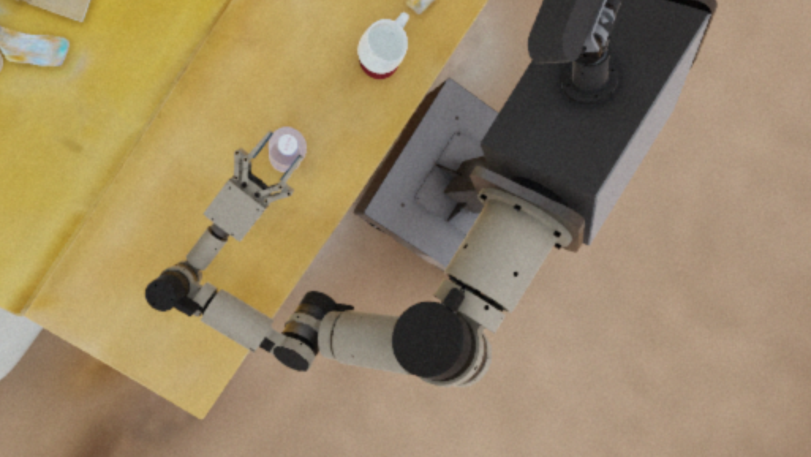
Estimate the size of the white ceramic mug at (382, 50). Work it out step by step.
Actual size ≈ 10.2 cm
Edges: (381, 72), (384, 19)
Apparent size = sqrt((384 - 381)^2 + (72 - 19)^2) = 53 px
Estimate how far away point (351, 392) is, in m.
1.992
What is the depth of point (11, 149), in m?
1.025
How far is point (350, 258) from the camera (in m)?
1.952
